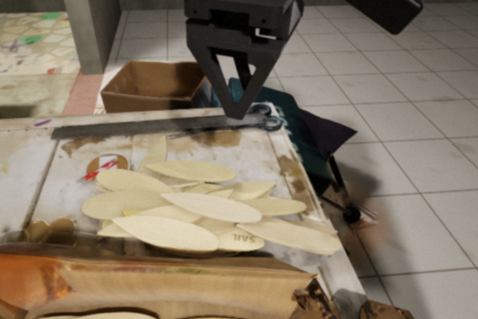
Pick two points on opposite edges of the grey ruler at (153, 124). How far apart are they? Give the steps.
Physical size ~ 32.3 cm
Opposite edges: (52, 132), (267, 117)
Size in the image = sqrt((267 - 52)**2 + (132 - 117)**2) = 216 px
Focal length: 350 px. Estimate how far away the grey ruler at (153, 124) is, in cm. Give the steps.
Depth = focal length * physical size / size in the image = 350 * 32.3 / 216 = 52.3 cm
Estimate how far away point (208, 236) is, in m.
0.332
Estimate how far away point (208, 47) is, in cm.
24.3
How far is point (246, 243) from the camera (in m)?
0.346
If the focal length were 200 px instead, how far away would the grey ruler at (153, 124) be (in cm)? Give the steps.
Depth = focal length * physical size / size in the image = 200 * 32.3 / 216 = 29.9 cm
